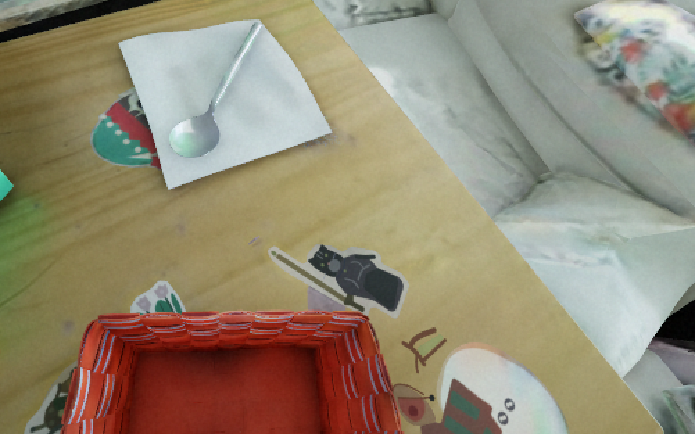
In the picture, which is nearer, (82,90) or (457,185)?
(82,90)

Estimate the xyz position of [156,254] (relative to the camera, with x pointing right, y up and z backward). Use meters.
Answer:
(-0.132, -0.025, -0.247)

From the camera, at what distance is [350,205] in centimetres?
30.9

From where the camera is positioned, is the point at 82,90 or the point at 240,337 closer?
the point at 240,337

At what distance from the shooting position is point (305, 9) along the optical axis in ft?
1.205

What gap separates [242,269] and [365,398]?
0.114 m

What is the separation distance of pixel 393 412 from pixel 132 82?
291 millimetres

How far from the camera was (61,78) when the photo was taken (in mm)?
260

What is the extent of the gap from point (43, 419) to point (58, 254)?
0.093 m

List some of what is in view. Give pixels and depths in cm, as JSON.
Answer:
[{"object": "silver spoon", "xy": [186, 133], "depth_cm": 27.2}]

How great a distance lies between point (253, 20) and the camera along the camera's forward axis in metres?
0.335

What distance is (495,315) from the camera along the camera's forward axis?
318 mm

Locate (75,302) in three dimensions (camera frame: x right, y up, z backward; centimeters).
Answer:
(-17.1, -5.4, -22.1)

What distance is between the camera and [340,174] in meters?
0.315

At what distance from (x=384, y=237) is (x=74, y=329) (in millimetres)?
220

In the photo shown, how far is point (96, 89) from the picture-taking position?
0.267 m

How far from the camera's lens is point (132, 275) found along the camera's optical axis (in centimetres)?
23.8

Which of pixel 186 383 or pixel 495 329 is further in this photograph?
pixel 495 329
